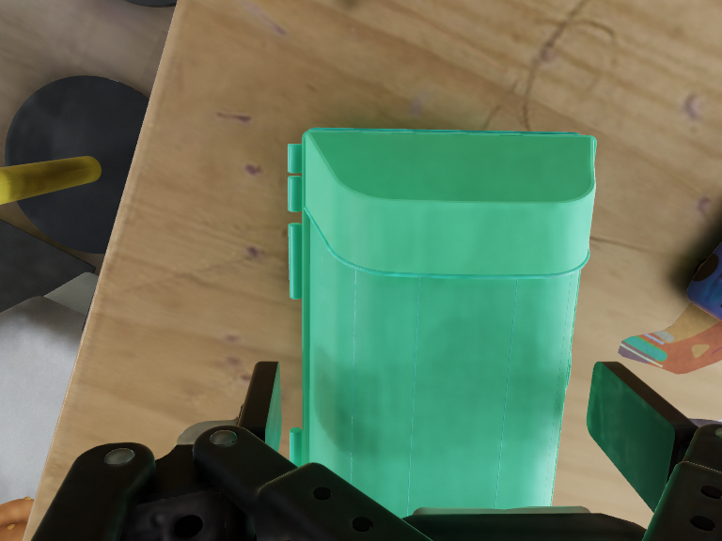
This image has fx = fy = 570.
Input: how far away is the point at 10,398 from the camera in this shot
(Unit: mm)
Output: It's roughly 790 mm from the lens.
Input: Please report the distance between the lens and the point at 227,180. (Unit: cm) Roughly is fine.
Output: Roughly 22 cm.
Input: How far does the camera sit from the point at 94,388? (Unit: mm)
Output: It's about 235 mm away.
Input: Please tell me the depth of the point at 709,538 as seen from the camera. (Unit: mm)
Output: Roughly 80 mm from the viewpoint.
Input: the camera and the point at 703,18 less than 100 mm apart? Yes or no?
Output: No
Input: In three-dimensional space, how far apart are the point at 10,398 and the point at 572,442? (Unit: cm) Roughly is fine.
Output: I get 81 cm.
